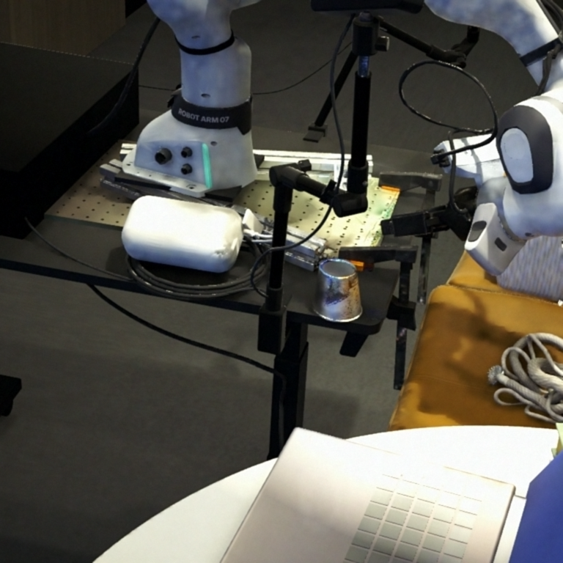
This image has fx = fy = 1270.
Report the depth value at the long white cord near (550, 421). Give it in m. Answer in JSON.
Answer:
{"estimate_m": 1.76}
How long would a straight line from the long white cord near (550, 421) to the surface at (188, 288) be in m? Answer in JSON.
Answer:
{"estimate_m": 0.55}
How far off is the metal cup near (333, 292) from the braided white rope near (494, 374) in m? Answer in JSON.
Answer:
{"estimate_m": 0.26}
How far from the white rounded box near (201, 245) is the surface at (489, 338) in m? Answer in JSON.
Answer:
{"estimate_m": 0.46}
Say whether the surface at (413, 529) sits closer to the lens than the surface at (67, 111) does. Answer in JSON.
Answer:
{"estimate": true}
